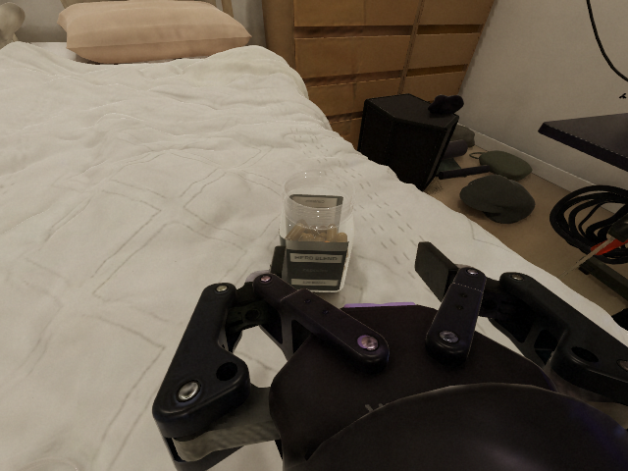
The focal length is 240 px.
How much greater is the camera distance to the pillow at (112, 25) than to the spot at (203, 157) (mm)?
Approx. 500mm
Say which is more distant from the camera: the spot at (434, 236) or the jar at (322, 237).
The spot at (434, 236)
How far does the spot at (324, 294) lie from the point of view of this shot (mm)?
Approx. 257mm
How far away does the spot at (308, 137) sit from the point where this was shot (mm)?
Approx. 470mm
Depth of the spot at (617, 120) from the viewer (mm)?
Approx. 437mm
